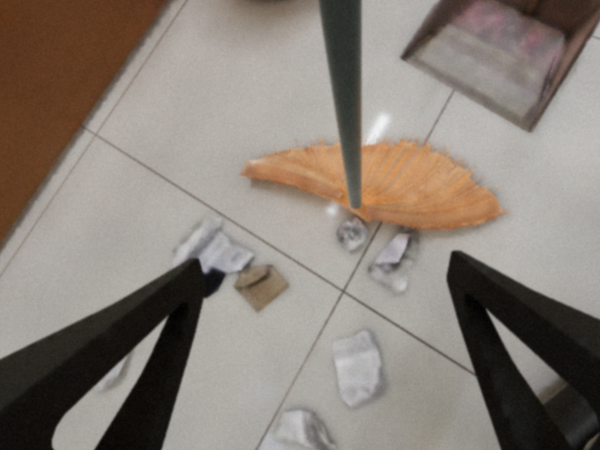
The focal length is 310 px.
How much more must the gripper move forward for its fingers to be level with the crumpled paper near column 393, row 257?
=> 30.6 cm.
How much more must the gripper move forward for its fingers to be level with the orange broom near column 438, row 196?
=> 36.1 cm.
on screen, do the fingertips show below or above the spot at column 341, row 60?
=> Below.
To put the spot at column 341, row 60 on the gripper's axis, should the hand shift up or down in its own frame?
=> Up.
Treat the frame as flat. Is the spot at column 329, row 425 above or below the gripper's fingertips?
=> Below.
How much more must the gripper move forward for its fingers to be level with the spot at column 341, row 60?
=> 7.3 cm.
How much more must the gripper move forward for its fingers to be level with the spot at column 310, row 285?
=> 30.7 cm.
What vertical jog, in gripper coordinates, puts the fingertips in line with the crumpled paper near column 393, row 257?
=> Down 26.2 cm.
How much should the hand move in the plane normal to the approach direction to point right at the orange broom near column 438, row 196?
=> Right 18.8 cm, down 18.0 cm.
